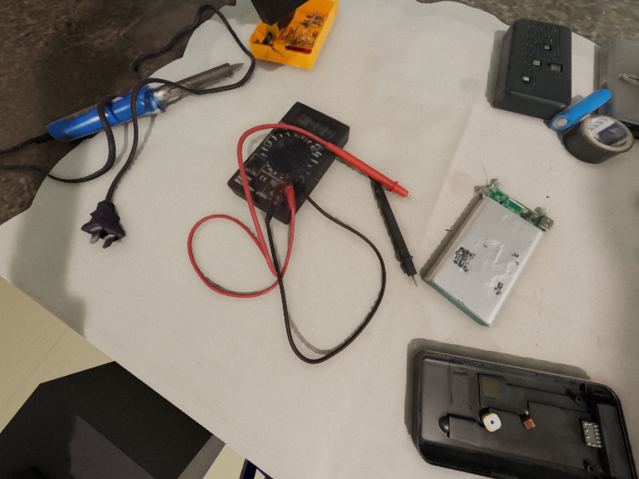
camera to the black power bank at (534,91) distance pls
Use m. Leave out the unit.
Answer:
0.215
Depth reading at the silver pouch battery at (489,258), in m? Leave out the unit.
Answer:
0.174
Check the photo: how much farther is the soldering iron at (72,122) than the spot at (579,292), in m? Leave out the unit.
Answer:
0.041
Give an estimate of the distance between the black tape roll at (580,143) and the spot at (256,62). Use m. Leave out the unit.
Answer:
0.394
Is the black plastic casing at (589,426) further back in the scene than the black power cord at (105,219)? Reply YES or NO.
Answer:
NO
how far apart the soldering iron at (72,122) and the black plastic casing at (589,426)
Use m. Leave out the unit.
Answer:
0.546
What's the distance between the black power cord at (105,219) and the black power bank at (534,91), in m? Leave out the unit.
Answer:
0.469
